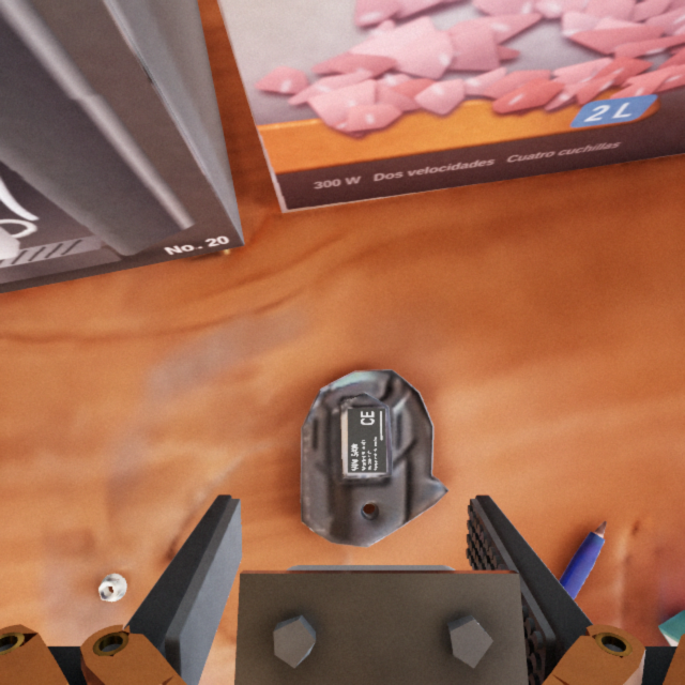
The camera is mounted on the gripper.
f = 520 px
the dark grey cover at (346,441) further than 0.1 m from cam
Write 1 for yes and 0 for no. 1
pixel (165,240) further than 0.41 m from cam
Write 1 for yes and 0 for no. 0
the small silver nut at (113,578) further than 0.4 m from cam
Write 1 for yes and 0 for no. 0
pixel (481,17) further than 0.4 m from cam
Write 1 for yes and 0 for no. 0
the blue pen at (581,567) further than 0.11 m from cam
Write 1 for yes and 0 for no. 1
